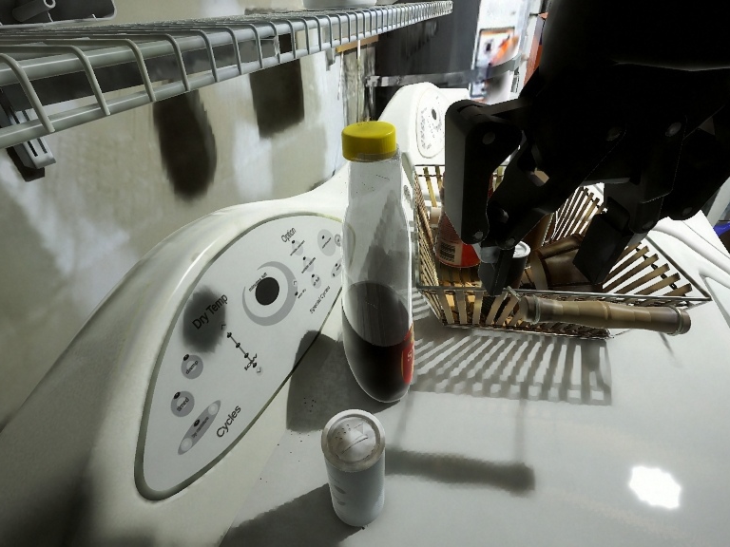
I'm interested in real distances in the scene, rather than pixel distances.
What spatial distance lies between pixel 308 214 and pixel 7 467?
32.2cm

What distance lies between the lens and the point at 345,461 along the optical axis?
0.751 ft

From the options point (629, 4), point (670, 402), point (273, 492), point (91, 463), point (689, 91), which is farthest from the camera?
point (670, 402)

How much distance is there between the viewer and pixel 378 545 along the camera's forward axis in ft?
0.87

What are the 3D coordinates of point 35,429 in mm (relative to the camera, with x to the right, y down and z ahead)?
(-214, 101, 232)

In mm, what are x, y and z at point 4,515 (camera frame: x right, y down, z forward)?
(-210, 141, 208)

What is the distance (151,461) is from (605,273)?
1.006ft

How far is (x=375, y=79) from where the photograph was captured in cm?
136.6

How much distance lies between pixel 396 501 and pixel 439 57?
1384 millimetres

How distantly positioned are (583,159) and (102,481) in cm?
30.5

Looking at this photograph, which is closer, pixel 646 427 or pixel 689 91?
pixel 689 91

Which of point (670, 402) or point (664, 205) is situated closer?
point (664, 205)

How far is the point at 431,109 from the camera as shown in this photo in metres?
0.86

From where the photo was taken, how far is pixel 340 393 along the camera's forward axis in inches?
14.48

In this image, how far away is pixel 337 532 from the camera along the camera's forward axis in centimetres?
27.1

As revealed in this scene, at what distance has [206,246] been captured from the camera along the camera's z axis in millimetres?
309

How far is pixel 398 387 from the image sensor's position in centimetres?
34.1
